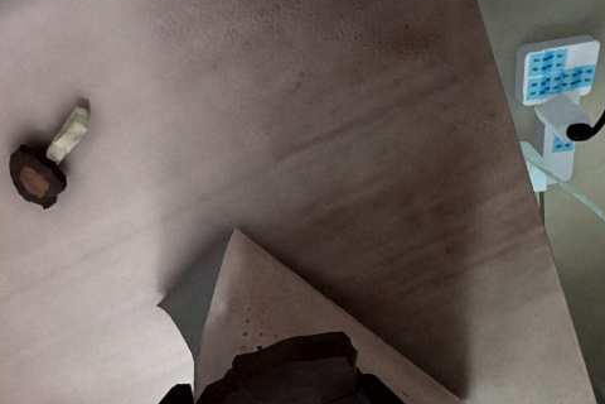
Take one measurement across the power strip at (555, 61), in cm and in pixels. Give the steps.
Physical size ~ 6.7 cm
Endpoints: (552, 40), (561, 90)
Size in pixels = sqrt((561 - 552)**2 + (90 - 40)**2) = 51 px
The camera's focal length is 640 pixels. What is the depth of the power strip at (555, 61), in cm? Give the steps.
Distance from the camera = focal length * physical size / size in pixels = 640 * 6.7 / 51 = 84.1 cm
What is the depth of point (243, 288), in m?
0.265
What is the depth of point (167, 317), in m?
0.312
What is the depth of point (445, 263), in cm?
30.4
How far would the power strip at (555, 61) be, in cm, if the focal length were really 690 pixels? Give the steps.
Distance from the camera = focal length * physical size / size in pixels = 690 * 6.7 / 51 = 90.6 cm
